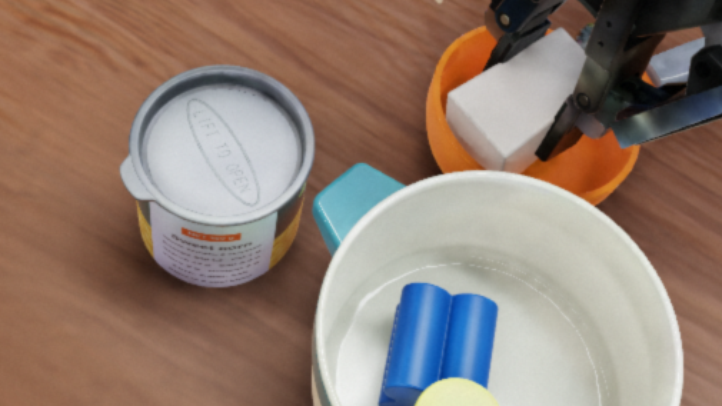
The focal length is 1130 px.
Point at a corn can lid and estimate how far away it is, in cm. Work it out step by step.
Pixel: (186, 125)
Edge pixels: (134, 116), (308, 174)
Span in pixels = sqrt((308 - 134)^2 + (174 - 116)^2) = 183 px
Real span ≈ 6.6 cm
Distance = focal length * real span / span in pixels = 1130 * 6.6 / 183 = 40.8 cm
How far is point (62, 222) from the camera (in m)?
0.44
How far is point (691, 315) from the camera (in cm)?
45.6
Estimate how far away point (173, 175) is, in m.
0.40
